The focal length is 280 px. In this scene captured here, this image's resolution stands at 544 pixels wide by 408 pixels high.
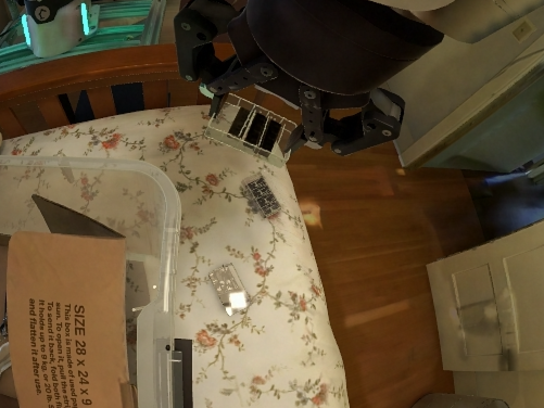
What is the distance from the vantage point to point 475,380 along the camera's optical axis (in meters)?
1.15

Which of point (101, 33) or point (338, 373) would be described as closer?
point (338, 373)

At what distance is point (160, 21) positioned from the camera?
21.04 inches

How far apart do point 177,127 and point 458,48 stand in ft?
5.58

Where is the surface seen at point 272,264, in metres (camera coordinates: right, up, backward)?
(0.000, -0.101, -0.466)

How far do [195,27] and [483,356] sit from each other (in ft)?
5.73

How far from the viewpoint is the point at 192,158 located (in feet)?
1.63

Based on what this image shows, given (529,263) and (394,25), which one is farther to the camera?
(529,263)

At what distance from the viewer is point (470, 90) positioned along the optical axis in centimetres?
125.0

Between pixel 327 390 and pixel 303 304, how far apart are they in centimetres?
16.7

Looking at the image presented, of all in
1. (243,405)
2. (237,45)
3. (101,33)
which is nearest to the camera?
(237,45)

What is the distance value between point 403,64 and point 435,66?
6.230 feet

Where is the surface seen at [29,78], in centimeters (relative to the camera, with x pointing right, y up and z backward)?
(-43.4, 23.4, -34.1)

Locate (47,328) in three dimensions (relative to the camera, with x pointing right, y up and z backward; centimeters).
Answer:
(-16.3, -8.5, -14.3)

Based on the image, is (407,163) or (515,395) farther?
(407,163)

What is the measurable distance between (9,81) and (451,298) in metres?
1.99

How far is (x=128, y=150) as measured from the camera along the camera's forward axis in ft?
1.55

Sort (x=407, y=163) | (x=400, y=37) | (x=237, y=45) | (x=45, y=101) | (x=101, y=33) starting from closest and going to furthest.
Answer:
(x=400, y=37)
(x=237, y=45)
(x=45, y=101)
(x=101, y=33)
(x=407, y=163)

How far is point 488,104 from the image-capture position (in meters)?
1.15

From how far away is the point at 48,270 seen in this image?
155 mm

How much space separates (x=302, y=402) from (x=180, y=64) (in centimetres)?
49.7

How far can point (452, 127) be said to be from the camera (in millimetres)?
1399

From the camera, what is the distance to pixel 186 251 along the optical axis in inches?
17.31
